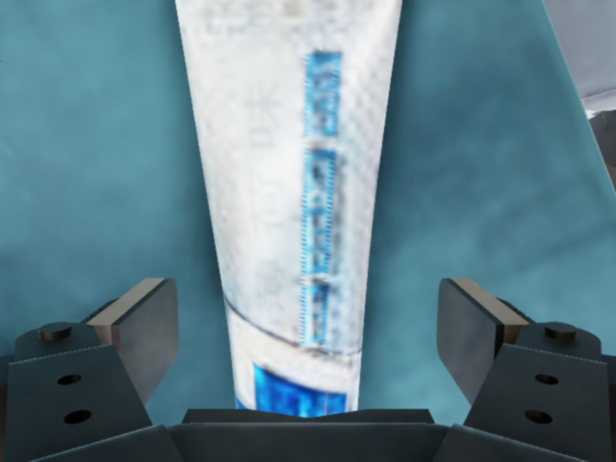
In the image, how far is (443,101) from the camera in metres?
0.130

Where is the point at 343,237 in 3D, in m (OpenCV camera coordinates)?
(0.009, 0.002, 0.121)

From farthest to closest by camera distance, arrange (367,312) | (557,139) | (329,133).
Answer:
(367,312)
(557,139)
(329,133)

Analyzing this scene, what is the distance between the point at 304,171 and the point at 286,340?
0.151 feet

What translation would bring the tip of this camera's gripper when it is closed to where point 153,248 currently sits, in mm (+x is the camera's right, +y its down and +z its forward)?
(-49, -17, 22)

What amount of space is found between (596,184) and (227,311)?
0.114 m

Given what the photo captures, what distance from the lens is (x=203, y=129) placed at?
0.118 metres

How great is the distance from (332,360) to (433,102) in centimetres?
7.7

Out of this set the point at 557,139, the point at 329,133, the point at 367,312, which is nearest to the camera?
the point at 329,133

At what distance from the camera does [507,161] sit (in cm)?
13.6

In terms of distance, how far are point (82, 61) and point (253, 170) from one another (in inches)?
2.29

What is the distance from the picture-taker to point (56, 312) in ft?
0.520

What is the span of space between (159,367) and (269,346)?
0.031 meters

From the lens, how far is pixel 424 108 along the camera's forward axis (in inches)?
5.13

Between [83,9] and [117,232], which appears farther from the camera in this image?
[117,232]

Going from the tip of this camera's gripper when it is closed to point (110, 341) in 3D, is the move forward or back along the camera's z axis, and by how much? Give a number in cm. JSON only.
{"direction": "back", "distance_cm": 3.9}

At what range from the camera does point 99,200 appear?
142 mm

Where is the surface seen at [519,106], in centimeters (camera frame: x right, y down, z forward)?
(5.9, -3.5, 13.0)

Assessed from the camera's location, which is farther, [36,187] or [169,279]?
[36,187]

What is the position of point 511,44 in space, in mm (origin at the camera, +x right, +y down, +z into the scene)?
(54, -49, 124)

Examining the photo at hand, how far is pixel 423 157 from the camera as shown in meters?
0.136

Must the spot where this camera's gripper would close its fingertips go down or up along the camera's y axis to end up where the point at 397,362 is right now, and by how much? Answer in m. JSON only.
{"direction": "down", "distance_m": 0.024}

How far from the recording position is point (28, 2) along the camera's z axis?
121mm

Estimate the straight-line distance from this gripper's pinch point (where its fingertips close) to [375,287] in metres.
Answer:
0.035

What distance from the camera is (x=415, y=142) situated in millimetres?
134

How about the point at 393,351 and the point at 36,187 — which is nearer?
the point at 36,187
